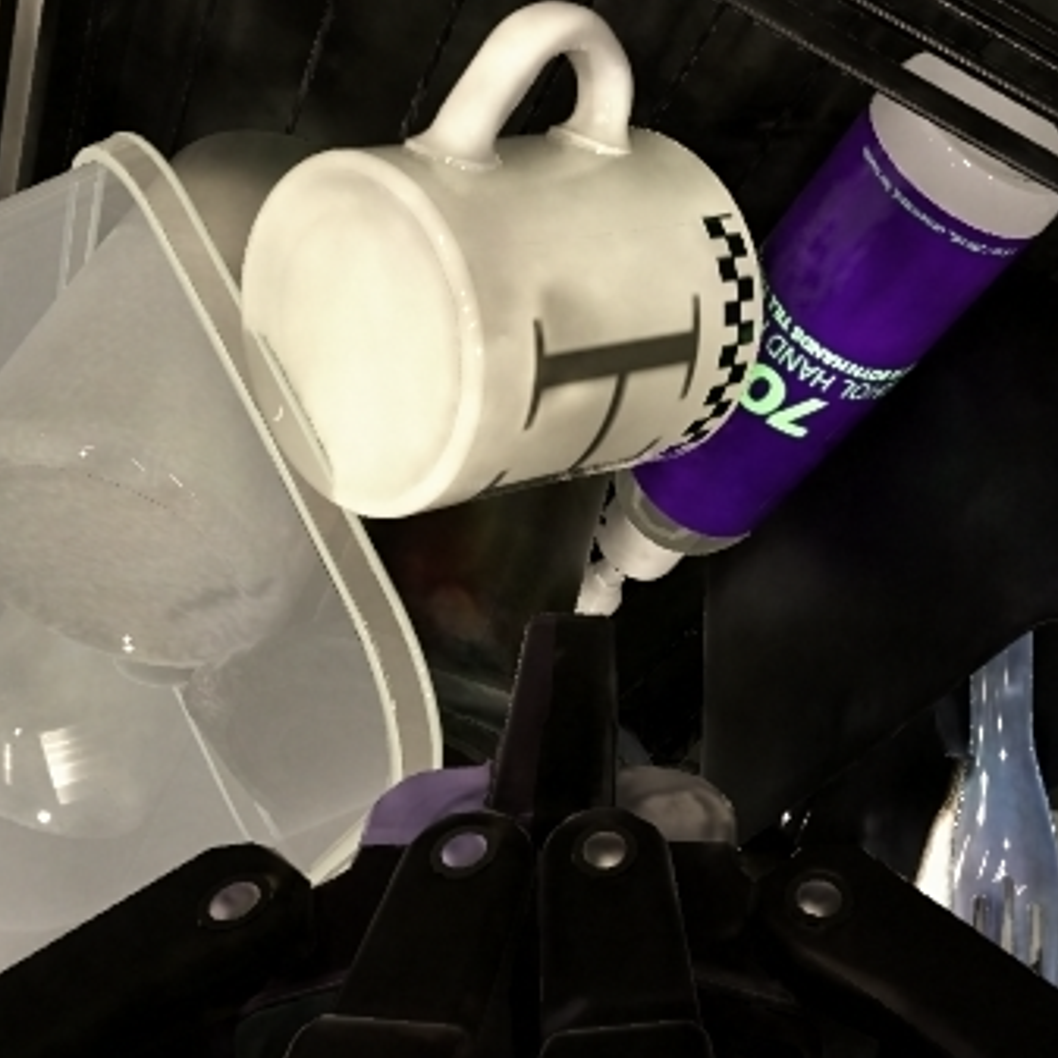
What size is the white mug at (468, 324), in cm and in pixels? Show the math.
True span ≈ 10.5 cm
Edge pixels: (315, 433), (702, 160)
Apparent span = √((702 - 315)² + (433 - 160)²) = 474 px
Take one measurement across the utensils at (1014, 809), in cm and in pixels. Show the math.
True span ≈ 2.2 cm
Edge pixels: (958, 809), (1051, 809)
Apparent span = 1051 - 958 = 93 px
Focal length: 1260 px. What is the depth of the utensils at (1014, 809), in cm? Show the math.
Distance = focal length × true span / apparent span = 1260 × 2.2 / 93 = 29.8 cm
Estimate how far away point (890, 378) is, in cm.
29.9
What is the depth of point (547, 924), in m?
0.102
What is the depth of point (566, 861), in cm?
10.9
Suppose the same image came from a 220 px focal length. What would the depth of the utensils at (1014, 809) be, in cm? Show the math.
Distance = focal length × true span / apparent span = 220 × 2.2 / 93 = 5.2 cm
